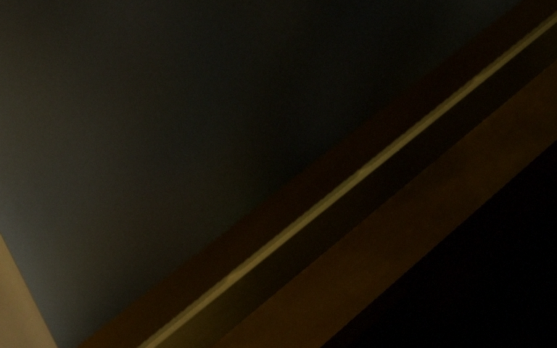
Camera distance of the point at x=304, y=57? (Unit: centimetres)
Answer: roughly 101.4 cm
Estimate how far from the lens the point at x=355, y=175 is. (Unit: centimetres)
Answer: roughly 111.0 cm
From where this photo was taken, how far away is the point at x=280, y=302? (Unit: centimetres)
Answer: roughly 106.8 cm
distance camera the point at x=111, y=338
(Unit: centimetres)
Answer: roughly 97.4 cm
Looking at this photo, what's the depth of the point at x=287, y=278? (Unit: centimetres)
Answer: roughly 108.4 cm
